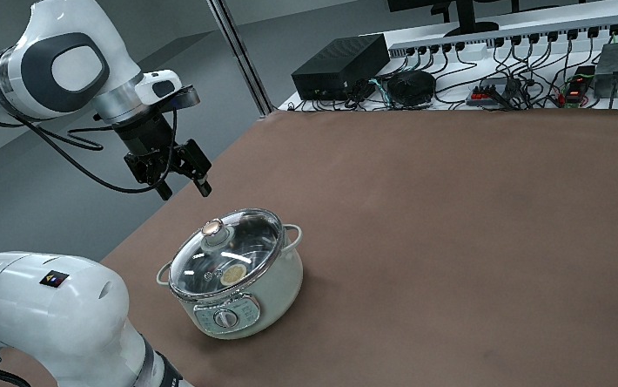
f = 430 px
camera-nearest of the electric pot near (210,316) and the point at (417,164) = The electric pot near (210,316)
the clear glass pot lid near (251,248) distance from viewpoint = 78.3 centimetres
the point at (165,326) depth from viewpoint = 92.6 centimetres
the point at (56,86) distance from lens = 51.5 centimetres
the point at (258,385) z-depth = 73.3 centimetres
